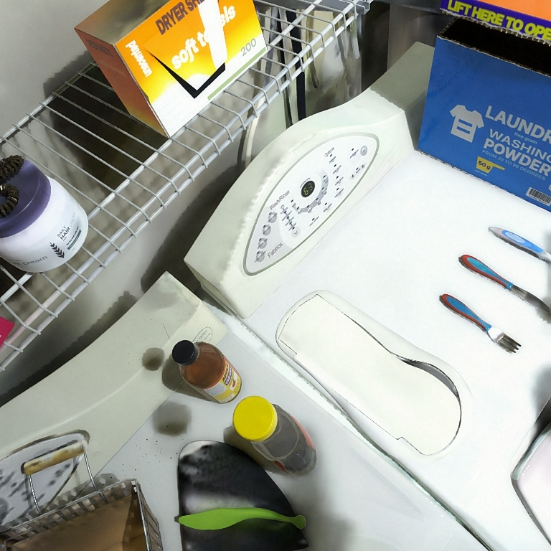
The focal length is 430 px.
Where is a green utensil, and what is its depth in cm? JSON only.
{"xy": [215, 520], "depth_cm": 60.5}
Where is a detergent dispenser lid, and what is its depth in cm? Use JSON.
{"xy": [412, 401], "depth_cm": 64.6}
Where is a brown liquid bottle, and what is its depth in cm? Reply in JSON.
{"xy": [218, 382], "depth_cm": 60.8}
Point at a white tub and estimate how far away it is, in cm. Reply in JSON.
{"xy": [64, 214], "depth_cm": 45.9}
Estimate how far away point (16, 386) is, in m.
0.928
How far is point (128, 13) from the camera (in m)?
0.465
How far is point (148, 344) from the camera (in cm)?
69.2
